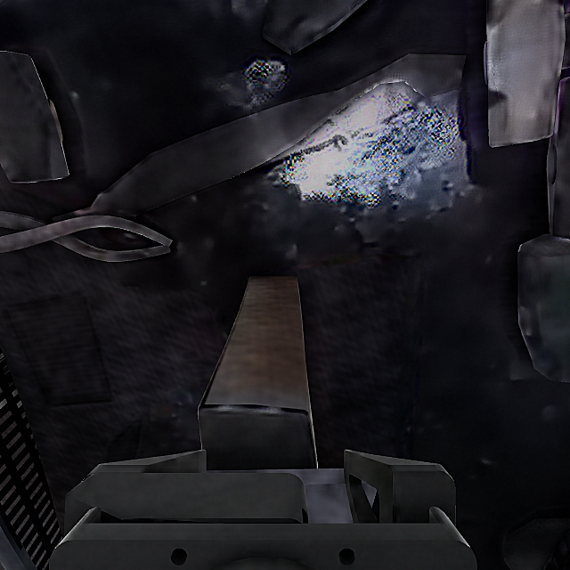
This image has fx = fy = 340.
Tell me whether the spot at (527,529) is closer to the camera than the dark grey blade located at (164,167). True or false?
False.
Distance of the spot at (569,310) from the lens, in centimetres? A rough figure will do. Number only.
36
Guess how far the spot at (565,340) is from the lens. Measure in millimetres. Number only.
379
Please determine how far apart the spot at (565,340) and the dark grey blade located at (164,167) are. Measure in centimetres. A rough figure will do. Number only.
48
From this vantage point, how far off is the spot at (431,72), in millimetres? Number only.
343
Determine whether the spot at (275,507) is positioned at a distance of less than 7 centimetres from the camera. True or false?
False.
